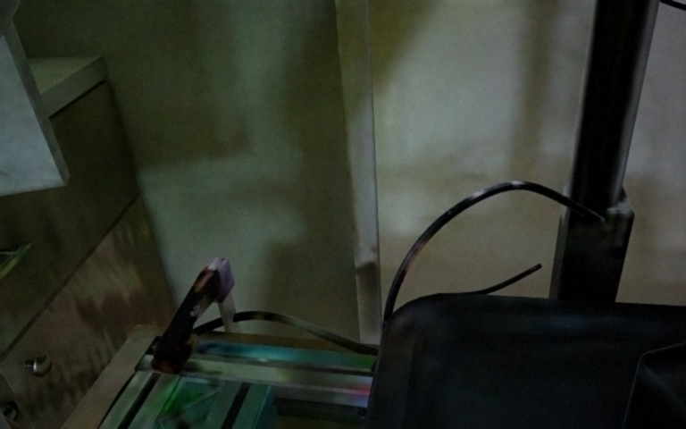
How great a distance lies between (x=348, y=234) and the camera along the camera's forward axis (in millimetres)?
1035

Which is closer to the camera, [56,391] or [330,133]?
[56,391]

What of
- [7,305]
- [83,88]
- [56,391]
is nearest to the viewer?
[7,305]

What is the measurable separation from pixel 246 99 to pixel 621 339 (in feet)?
2.53

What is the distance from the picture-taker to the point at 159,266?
110.0 centimetres

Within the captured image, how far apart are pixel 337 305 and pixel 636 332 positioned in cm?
92.1

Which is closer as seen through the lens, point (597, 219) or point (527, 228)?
point (597, 219)

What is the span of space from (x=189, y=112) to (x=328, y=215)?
0.999ft

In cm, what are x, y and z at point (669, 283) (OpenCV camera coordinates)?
(61.5, 13.0, 103.3)

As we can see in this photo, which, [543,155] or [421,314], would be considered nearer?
[421,314]

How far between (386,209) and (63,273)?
21.27 inches

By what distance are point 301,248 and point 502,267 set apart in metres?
0.39

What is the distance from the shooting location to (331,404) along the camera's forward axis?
439 millimetres

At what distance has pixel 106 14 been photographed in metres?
0.86

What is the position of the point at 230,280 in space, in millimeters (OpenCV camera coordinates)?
(-108, 63, 528)

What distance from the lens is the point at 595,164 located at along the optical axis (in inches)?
15.23

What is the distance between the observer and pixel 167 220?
106.4cm

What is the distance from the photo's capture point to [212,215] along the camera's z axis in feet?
3.43

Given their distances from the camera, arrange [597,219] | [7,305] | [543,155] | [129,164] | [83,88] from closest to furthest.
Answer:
1. [597,219]
2. [7,305]
3. [83,88]
4. [543,155]
5. [129,164]

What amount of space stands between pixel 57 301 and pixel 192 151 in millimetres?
335

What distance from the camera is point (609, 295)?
0.44 meters

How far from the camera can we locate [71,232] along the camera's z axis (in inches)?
32.06

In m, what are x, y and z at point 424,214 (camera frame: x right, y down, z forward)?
(0.151, 0.001, 1.011)
